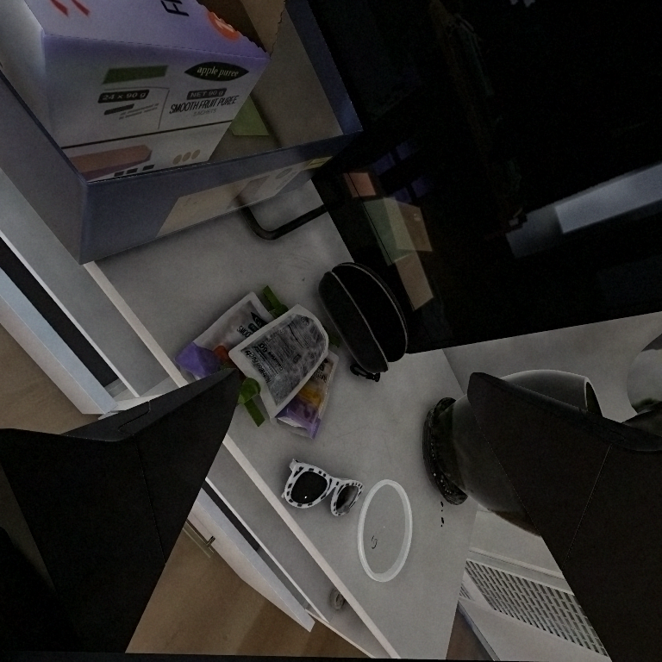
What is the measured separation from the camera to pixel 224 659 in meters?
0.036

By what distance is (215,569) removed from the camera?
2.562ft

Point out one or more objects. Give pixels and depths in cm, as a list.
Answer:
- white ring (384, 533): 40.6 cm
- white sunglasses (302, 480): 30.5 cm
- food pouch (280, 344): 30.8 cm

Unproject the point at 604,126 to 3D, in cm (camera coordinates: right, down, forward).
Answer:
(21.8, -16.3, 23.6)

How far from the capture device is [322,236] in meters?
0.439

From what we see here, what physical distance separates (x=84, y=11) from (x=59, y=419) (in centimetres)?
75.3

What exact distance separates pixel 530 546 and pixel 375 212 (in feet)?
3.341

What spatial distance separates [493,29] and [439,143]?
83mm

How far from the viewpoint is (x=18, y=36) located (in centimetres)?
14.0

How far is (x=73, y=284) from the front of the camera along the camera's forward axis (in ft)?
1.260

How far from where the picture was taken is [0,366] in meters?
0.586

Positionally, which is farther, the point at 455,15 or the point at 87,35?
the point at 455,15

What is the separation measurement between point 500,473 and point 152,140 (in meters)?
0.527

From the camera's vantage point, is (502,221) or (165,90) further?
(502,221)

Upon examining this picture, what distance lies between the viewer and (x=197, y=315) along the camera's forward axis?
0.940 feet

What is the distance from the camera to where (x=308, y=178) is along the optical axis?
373mm

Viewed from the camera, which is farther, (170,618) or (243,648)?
(243,648)

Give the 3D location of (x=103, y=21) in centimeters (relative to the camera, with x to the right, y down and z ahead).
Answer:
(-10.9, -14.8, 14.2)
